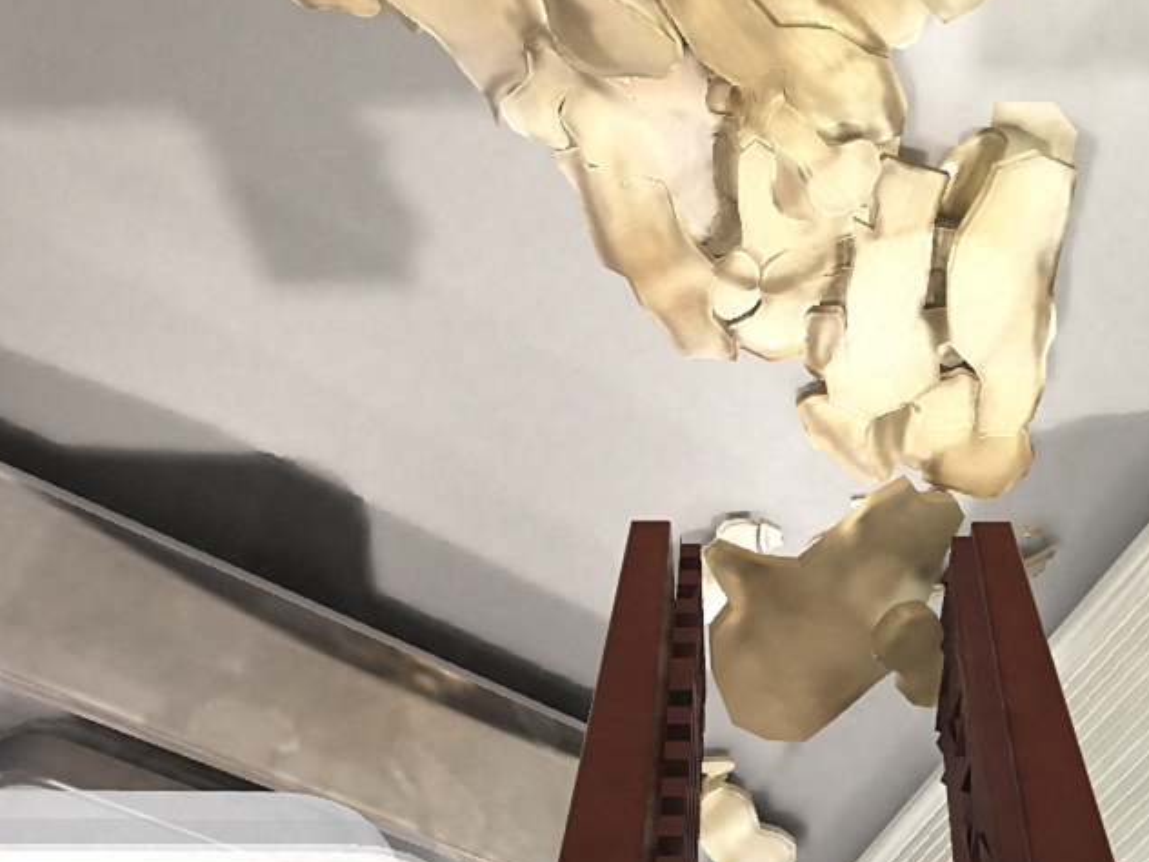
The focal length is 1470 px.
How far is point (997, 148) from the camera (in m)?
0.294
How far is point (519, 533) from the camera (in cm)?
34.9
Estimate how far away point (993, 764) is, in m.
0.119
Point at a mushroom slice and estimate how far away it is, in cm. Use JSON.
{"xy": [855, 622], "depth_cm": 14.8}
